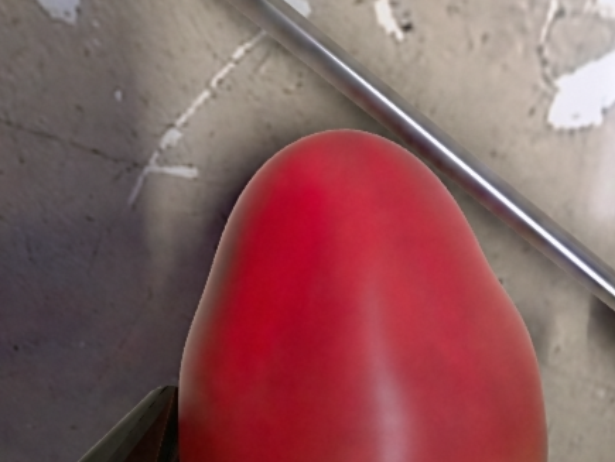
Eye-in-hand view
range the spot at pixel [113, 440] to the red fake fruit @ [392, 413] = 1.8 in
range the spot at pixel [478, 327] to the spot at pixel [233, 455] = 1.4 in
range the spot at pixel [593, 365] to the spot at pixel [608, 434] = 0.8 in
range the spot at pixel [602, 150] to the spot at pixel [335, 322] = 2.5 in
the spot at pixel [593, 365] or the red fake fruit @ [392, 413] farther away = the spot at pixel [593, 365]
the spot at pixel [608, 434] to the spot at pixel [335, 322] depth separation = 2.3 in
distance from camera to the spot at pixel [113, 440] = 3.7 in
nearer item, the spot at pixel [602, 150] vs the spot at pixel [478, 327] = the spot at pixel [478, 327]
